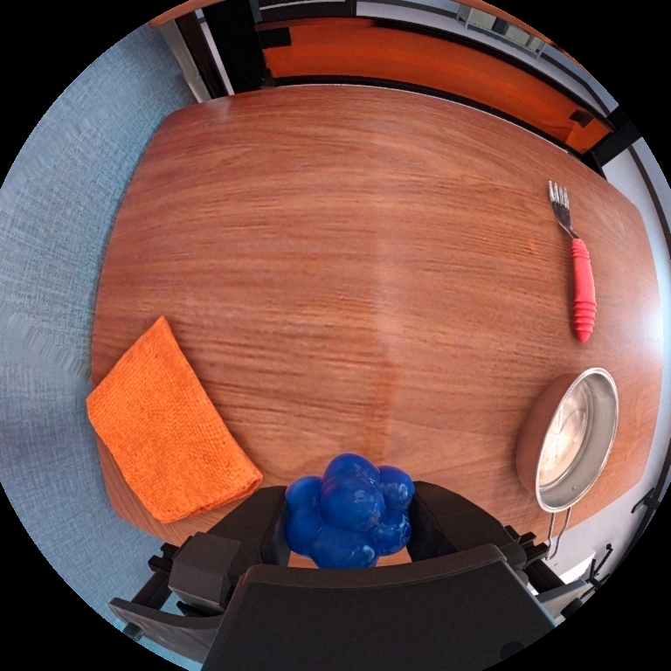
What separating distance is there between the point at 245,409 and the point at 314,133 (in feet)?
0.60

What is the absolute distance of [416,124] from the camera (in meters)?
0.14

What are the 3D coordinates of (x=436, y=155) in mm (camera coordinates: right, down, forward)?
(70, -125, 134)

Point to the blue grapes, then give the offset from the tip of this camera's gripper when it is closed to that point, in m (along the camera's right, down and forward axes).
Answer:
(362,493), offset (0.003, -0.021, -0.020)

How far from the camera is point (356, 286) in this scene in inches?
5.07

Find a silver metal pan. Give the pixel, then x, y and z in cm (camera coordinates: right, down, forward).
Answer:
[584, 403], at (19.2, 5.2, 12.2)

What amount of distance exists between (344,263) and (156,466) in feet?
0.55

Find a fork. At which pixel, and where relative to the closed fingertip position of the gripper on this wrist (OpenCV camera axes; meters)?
(582, 312), offset (0.168, -0.079, 0.038)

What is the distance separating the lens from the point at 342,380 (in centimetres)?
12.6

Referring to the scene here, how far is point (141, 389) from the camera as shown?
11.8 centimetres

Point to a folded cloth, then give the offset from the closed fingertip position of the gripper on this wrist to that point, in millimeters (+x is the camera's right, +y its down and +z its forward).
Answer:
[138, 406], offset (-126, -19, 41)

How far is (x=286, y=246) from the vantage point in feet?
0.43

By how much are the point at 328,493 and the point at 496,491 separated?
138 millimetres

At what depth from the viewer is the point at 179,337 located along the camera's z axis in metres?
0.13

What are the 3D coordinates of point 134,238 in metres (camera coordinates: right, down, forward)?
(-0.147, -0.070, 0.133)

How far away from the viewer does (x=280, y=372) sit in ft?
0.41

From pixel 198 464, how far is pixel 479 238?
0.697 ft

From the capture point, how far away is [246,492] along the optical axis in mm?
117
